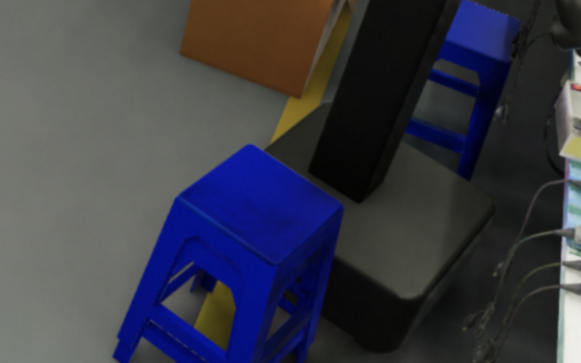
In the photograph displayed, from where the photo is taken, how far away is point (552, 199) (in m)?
3.59

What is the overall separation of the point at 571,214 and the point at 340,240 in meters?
0.70

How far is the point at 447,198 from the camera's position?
115.53 inches

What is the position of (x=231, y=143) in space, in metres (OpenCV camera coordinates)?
(-0.194, -0.125, 3.373)

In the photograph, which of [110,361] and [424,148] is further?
[424,148]

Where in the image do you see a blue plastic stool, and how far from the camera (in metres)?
(237,229), 2.233 metres

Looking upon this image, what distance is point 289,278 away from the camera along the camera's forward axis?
2324mm

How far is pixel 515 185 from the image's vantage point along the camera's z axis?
3599 mm

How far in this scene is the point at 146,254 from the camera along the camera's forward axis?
291.5 centimetres

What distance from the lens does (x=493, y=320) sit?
3.08m

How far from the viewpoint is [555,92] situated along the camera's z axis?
4111 millimetres

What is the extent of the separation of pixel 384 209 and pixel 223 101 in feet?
3.01

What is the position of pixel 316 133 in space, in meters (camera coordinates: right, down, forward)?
(0.074, -0.138, 3.000)

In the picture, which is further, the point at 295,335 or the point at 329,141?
the point at 329,141

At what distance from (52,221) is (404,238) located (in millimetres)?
993

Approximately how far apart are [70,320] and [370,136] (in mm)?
918

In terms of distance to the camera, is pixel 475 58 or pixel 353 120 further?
pixel 475 58

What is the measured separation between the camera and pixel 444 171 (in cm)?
302.4
